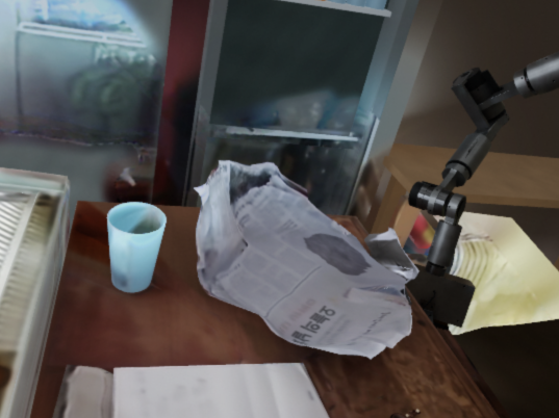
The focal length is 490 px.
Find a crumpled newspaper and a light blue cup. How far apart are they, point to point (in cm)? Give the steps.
Crumpled newspaper: pixel (258, 268), depth ≈ 79.2 cm
Light blue cup: pixel (142, 246), depth ≈ 65.0 cm
Gap in the image plane ≈ 17.2 cm
Depth gap = 79.2 - 65.0 = 14.2 cm
Straight-line distance = sqrt(gap in the image plane^2 + depth gap^2) = sqrt(17.2^2 + 14.2^2) = 22.3 cm
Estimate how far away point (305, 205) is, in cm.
90.5
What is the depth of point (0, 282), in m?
0.557
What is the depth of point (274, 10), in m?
1.381
